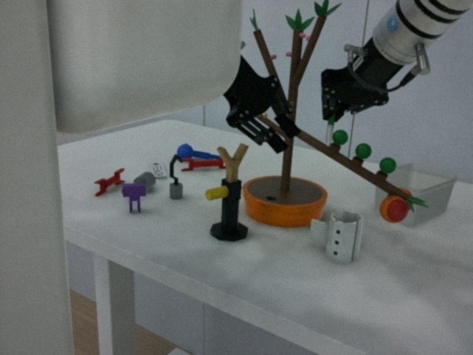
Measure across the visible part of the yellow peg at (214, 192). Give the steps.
Real span ≈ 3.1 cm
Opposite edges: (205, 195), (227, 190)
Apparent span = √((227 − 205)² + (195 − 190)²) = 23 px
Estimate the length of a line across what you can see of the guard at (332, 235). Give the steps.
Real span ≈ 6.7 cm
Opposite edges: (310, 232), (360, 239)
Apparent span = √((360 − 310)² + (239 − 232)²) = 50 px
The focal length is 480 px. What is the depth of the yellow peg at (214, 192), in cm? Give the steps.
Depth = focal length × real span ÷ apparent span = 480 × 3.1 ÷ 23 = 64.7 cm
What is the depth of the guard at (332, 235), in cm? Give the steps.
Depth = focal length × real span ÷ apparent span = 480 × 6.7 ÷ 50 = 64.3 cm
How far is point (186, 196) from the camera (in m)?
0.802
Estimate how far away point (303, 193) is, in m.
0.743
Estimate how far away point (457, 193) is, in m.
0.875
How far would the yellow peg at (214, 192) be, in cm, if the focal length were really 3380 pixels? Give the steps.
Depth = focal length × real span ÷ apparent span = 3380 × 3.1 ÷ 23 = 455.6 cm
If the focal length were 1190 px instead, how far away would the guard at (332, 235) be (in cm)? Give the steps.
Depth = focal length × real span ÷ apparent span = 1190 × 6.7 ÷ 50 = 159.5 cm
